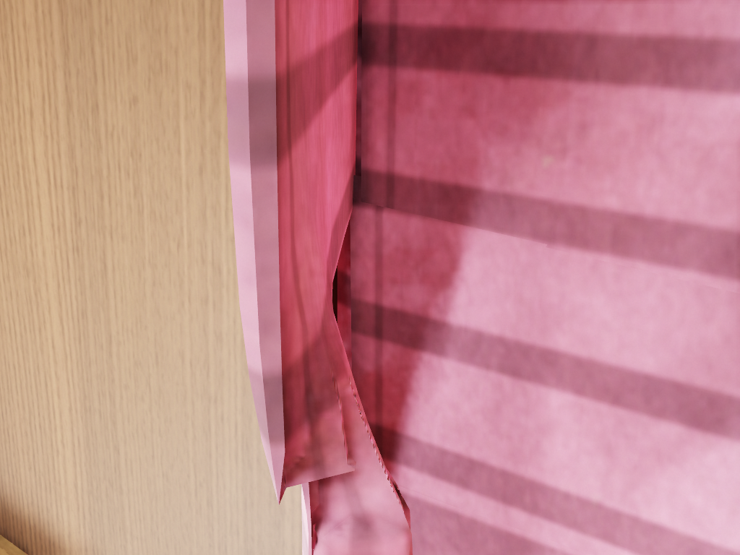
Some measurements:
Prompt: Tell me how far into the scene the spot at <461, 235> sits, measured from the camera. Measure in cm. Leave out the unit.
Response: 15.0

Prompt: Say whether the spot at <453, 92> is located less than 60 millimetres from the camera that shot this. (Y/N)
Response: N

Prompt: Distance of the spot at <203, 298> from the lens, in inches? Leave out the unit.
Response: 8.4

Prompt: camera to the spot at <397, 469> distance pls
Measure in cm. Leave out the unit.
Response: 17.4

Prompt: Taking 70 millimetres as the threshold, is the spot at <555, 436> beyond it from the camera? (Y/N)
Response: Y

